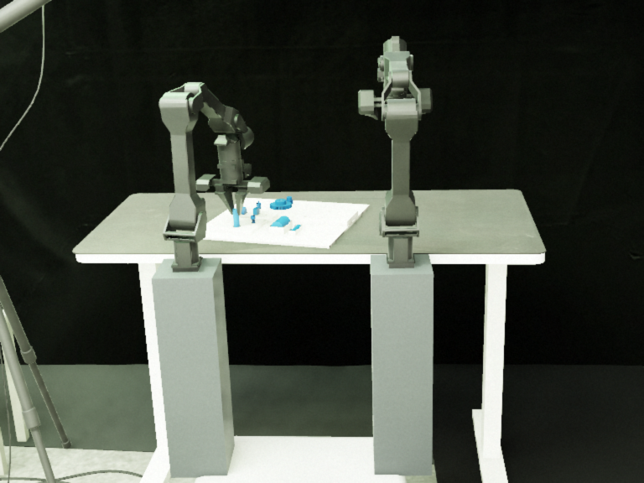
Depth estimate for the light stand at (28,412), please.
It's about 6.9 feet away.

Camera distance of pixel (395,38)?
Maybe 7.0 feet.

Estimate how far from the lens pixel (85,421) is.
9.4 feet from the camera.

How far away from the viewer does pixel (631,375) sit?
10.0 feet from the camera.

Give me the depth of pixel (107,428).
That's 9.3 feet.

